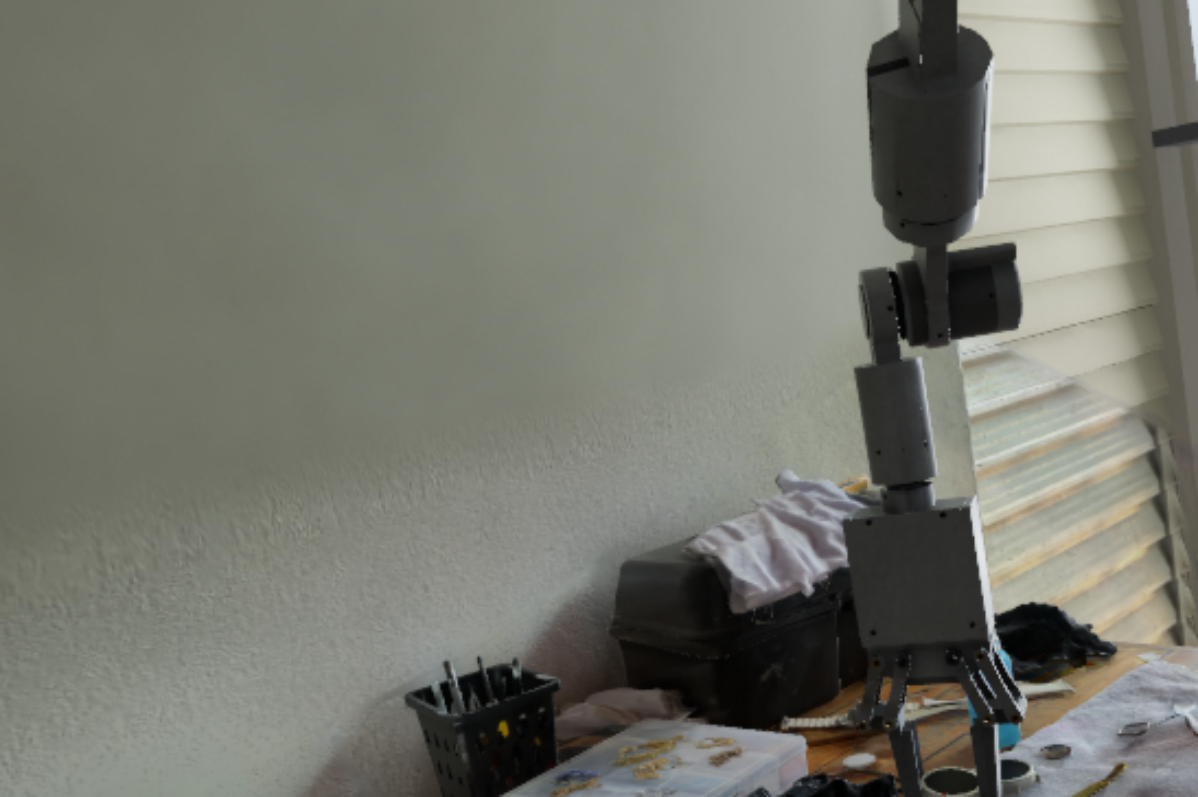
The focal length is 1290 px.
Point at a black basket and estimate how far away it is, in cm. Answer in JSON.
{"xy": [432, 719], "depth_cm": 110.0}
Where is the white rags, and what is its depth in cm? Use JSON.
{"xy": [807, 546], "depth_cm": 126.3}
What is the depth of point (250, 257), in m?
1.085
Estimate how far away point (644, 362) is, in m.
1.409
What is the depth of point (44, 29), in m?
0.974
